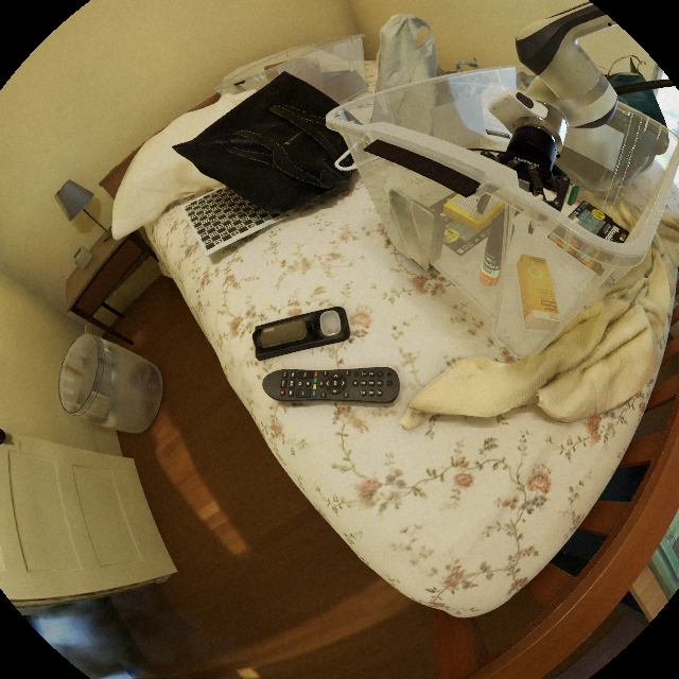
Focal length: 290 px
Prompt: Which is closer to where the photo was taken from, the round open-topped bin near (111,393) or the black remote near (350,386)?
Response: The black remote.

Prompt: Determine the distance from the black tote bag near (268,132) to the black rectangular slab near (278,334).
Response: Around 0.548 metres.

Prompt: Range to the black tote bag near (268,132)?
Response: Around 0.592 metres.

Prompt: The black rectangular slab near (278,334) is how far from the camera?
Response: Around 0.443 metres.

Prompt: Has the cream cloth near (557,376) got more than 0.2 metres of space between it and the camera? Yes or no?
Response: Yes.

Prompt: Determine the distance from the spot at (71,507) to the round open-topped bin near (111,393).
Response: Around 0.583 metres.

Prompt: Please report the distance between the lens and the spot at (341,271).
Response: Around 0.497 metres.

